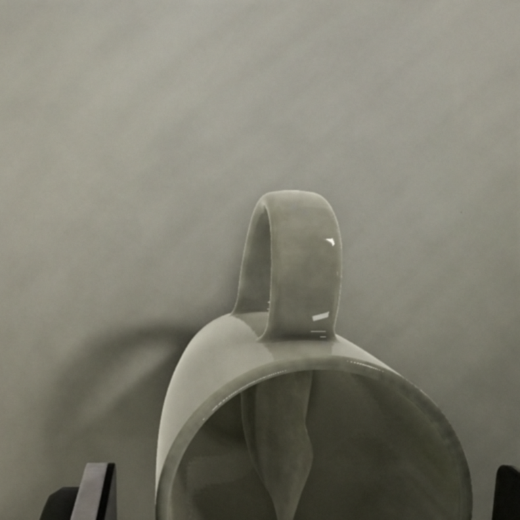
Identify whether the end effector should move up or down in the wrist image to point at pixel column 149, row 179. Up, in the image.
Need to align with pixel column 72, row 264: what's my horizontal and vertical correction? About 6.3 cm left and 4.2 cm up.
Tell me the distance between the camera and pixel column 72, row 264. I'd say 23.8 cm.
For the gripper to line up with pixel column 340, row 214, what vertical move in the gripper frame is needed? A correction of 6.0 cm up.
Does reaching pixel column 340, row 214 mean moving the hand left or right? Right, no doubt.
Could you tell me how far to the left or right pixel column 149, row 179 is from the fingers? Estimate: 3.5 cm left.
